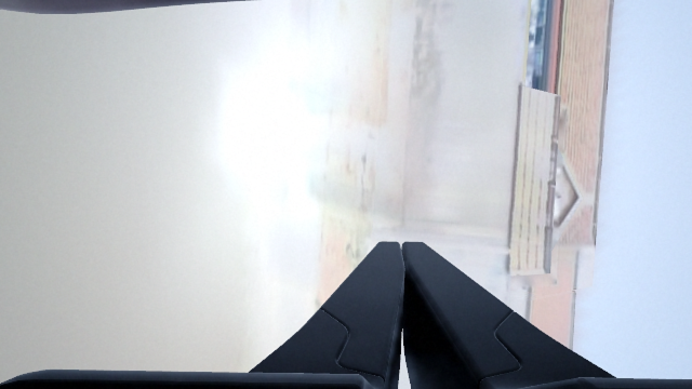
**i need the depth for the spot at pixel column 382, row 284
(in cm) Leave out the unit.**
8.9

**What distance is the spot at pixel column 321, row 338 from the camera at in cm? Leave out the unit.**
7.1

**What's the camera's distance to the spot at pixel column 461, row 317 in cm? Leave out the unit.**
7.8

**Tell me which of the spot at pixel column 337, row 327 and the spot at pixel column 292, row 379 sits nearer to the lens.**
spot at pixel column 292, row 379

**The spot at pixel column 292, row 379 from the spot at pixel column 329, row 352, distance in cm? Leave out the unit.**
2.8

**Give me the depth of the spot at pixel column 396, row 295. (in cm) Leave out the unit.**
8.5

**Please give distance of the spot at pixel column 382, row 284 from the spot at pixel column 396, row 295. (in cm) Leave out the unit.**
0.5

